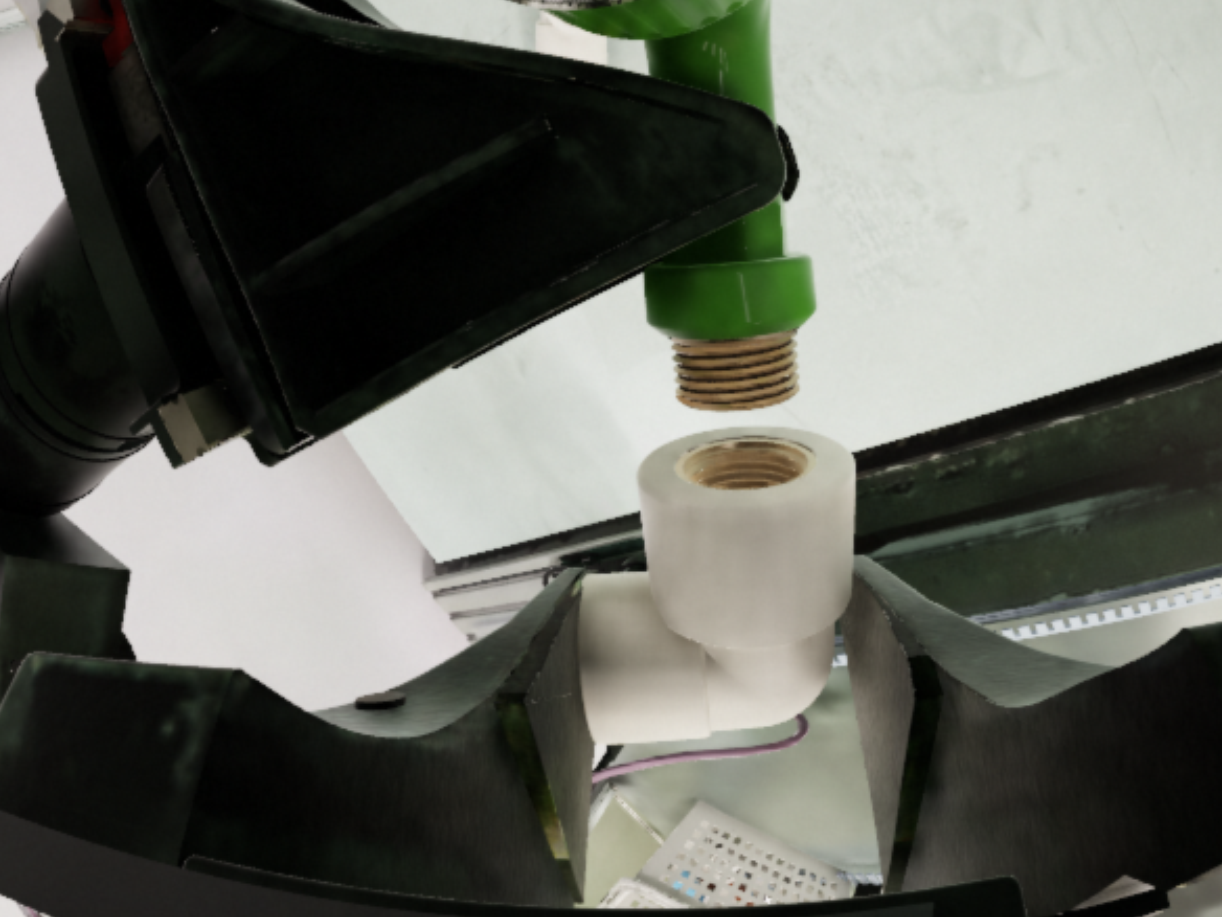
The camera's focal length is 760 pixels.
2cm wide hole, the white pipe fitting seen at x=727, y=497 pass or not no
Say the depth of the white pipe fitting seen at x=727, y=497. around 0.113m
